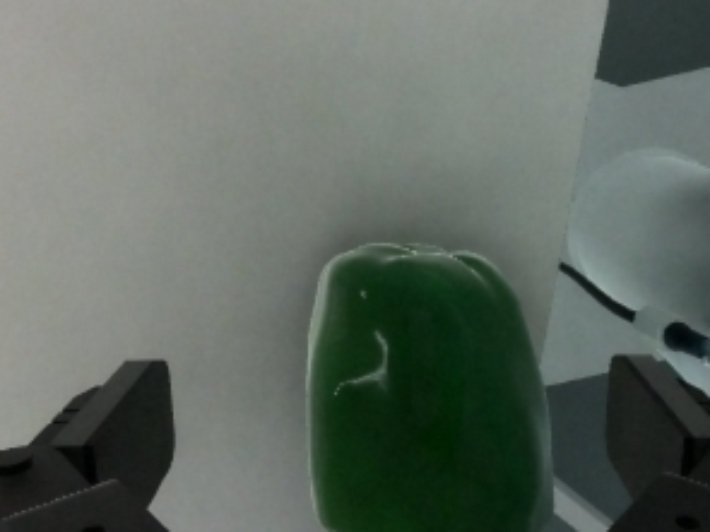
Q1. Need depth of the green bell pepper seen at <386, 448> from the camera. Measure in metres.
A1. approx. 0.192 m

Q2. Which sits further from the lens, the point at <379, 326> or the point at <299, 225>?
A2. the point at <299, 225>

Q3. What is the direct line distance between the green bell pepper seen at <386, 448> and the point at <564, 162> in metres?
A3. approx. 0.109 m

Q4. Where along the depth axis is the point at <564, 162>, counting from the camera in metres?
A4. approx. 0.238 m

